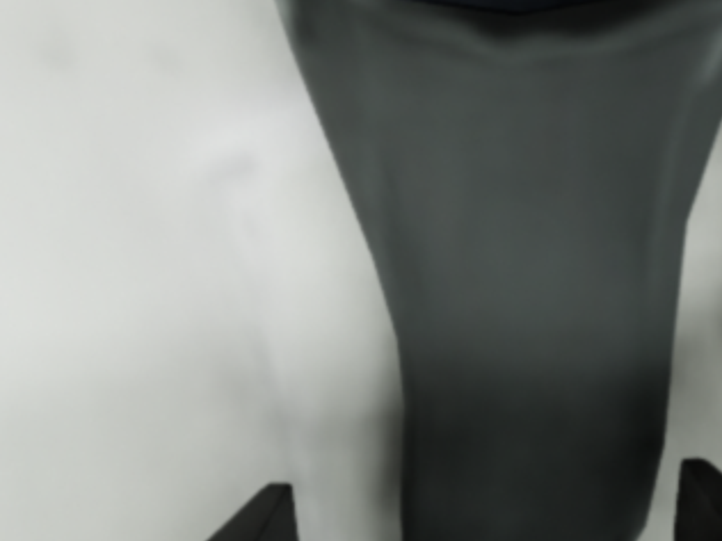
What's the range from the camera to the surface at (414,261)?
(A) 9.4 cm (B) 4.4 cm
A

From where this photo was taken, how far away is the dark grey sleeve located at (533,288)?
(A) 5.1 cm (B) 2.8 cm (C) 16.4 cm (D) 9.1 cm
D

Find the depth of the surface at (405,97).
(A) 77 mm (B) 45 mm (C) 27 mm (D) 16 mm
A

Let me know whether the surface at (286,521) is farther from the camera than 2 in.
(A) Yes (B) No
A

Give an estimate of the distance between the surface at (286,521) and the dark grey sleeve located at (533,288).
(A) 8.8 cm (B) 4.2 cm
B

